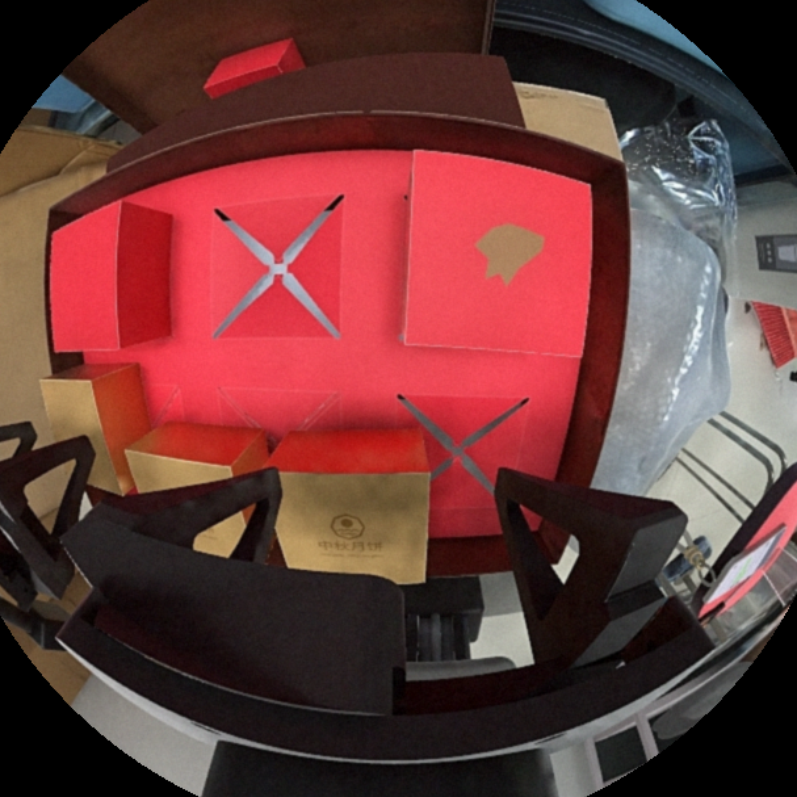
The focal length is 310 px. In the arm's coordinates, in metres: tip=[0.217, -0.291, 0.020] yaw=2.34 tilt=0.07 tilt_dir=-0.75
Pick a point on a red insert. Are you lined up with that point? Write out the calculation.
Red insert: pixel (303, 357)
Where the gripper would land: (397, 421)
Offset right in the image ~ -0.053 m
Offset up in the image ~ 0.039 m
Image right, in the arm's axes = (cos(yaw), sin(yaw)) = (cos(2.34), sin(2.34)) = (-0.696, 0.718)
Image up, in the arm's axes = (-sin(yaw), cos(yaw)) = (-0.718, -0.696)
Move = offset right * image right + offset up * image up = -0.053 * (-0.696, 0.718) + 0.039 * (-0.718, -0.696) = (0.009, -0.065) m
Goal = tip + move = (0.217, -0.291) + (0.009, -0.065) = (0.226, -0.356) m
Length of the move = sqrt(0.009**2 + (-0.065)**2) = 0.066 m
Lined up (within 0.02 m)? 0.066 >= 0.02, so no
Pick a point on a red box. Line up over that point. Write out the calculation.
Red box: pixel (519, 239)
Where the gripper would land: (397, 421)
Offset right in the image ~ 0.051 m
Offset up in the image ~ 0.096 m
Image right, in the arm's axes = (cos(yaw), sin(yaw)) = (cos(2.34), sin(2.34)) = (-0.696, 0.718)
Image up, in the arm's axes = (-sin(yaw), cos(yaw)) = (-0.718, -0.696)
Move = offset right * image right + offset up * image up = 0.051 * (-0.696, 0.718) + 0.096 * (-0.718, -0.696) = (-0.104, -0.030) m
Goal = tip + move = (0.217, -0.291) + (-0.104, -0.030) = (0.113, -0.321) m
Length of the move = sqrt((-0.104)**2 + (-0.030)**2) = 0.108 m
Lined up before moving (within 0.02 m)? 0.108 >= 0.02, so no
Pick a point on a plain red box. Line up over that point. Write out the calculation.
Plain red box: pixel (125, 277)
Where the gripper would land: (397, 421)
Offset right in the image ~ -0.140 m
Offset up in the image ~ 0.094 m
Image right, in the arm's axes = (cos(yaw), sin(yaw)) = (cos(2.34), sin(2.34)) = (-0.696, 0.718)
Image up, in the arm's axes = (-sin(yaw), cos(yaw)) = (-0.718, -0.696)
Move = offset right * image right + offset up * image up = -0.140 * (-0.696, 0.718) + 0.094 * (-0.718, -0.696) = (0.030, -0.166) m
Goal = tip + move = (0.217, -0.291) + (0.030, -0.166) = (0.247, -0.457) m
Length of the move = sqrt(0.030**2 + (-0.166)**2) = 0.169 m
Lined up before moving (within 0.02 m)? 0.169 >= 0.02, so no
